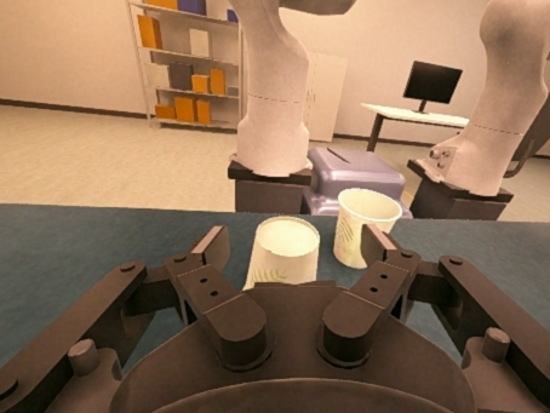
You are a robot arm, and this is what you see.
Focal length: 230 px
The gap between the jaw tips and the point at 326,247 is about 0.173 metres.
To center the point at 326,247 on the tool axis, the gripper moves 0.043 metres right and 0.086 metres down.
